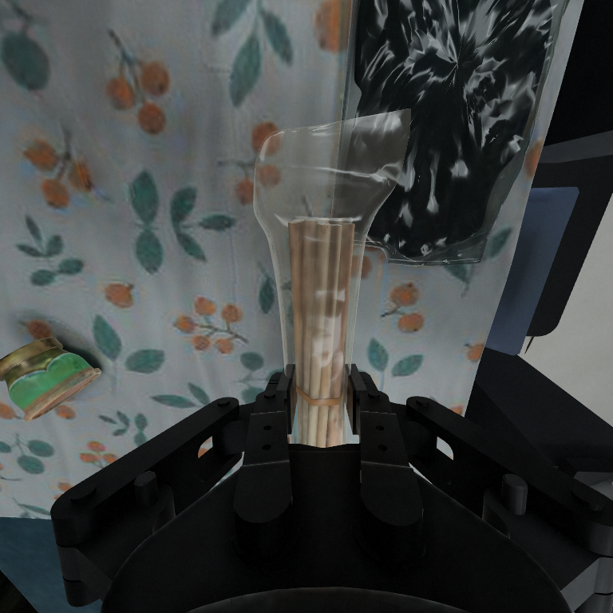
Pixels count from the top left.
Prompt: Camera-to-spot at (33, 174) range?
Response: 20.0 centimeters.

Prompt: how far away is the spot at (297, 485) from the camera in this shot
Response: 6.6 centimeters.

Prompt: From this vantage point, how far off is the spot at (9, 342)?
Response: 26.0 centimeters.

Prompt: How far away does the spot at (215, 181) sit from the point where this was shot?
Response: 19.9 centimeters.

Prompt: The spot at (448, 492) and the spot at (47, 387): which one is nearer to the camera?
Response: The spot at (448, 492).

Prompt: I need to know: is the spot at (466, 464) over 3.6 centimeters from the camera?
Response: Yes.

